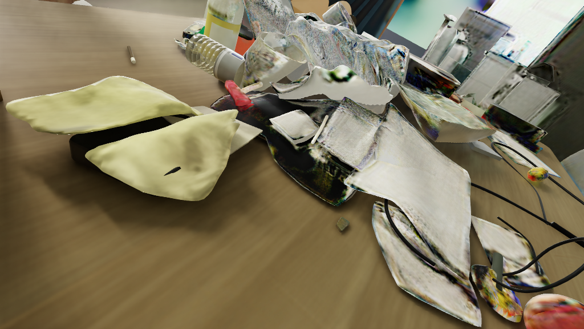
### how far the yellow cloth at [194, 142] from the point at [21, 79]
Tell me briefly.
Just about 0.238m.

### how far the crumpled bag at [352, 84] from the grey-white rectangular slab at [346, 138]
Tell me briefly.
Just about 0.127m.

### how far the point at [402, 105] from the off-white curved square at [288, 124]
Tell me briefly.
Just about 0.608m.

